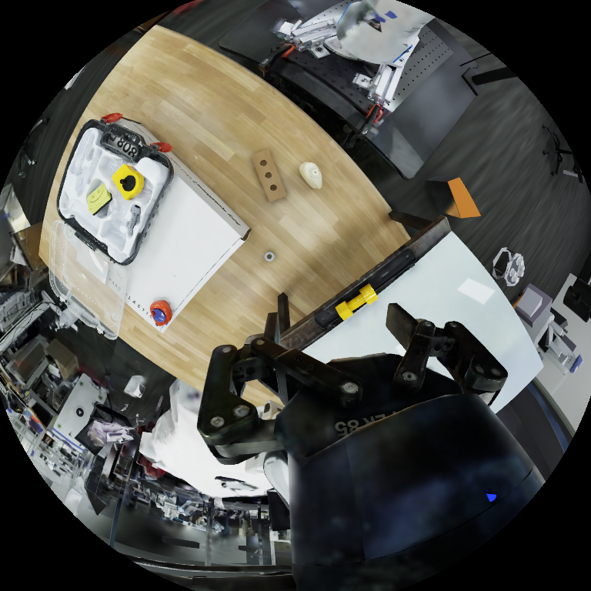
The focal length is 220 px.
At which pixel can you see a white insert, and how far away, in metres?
[84,177], 0.234 metres

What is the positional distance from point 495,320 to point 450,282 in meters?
0.104

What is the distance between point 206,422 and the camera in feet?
0.208

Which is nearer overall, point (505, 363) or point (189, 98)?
point (505, 363)

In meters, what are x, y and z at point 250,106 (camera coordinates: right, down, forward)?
(-0.098, -0.413, 0.335)

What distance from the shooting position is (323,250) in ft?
1.685

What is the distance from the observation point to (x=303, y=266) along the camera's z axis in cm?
53.0

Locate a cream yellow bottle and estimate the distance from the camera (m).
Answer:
(308, 168), 0.352 m

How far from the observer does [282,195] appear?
0.434 metres

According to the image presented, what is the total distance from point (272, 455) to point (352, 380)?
327 mm

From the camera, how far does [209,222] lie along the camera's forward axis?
0.354m

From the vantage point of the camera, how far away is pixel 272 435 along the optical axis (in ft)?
0.222

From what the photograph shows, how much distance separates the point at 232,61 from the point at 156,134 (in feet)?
0.820

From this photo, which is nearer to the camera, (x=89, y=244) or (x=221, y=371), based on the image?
(x=221, y=371)

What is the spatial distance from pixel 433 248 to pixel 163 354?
0.828m

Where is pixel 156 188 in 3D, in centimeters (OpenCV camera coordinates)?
(-22.4, -17.3, 26.7)

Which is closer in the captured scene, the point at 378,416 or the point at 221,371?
the point at 378,416

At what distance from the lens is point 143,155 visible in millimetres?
248

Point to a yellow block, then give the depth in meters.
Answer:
(103, 195), 0.249 meters

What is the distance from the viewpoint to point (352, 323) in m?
0.358

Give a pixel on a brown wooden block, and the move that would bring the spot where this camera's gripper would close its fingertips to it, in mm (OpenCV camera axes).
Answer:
(270, 195), offset (-84, -229, 258)
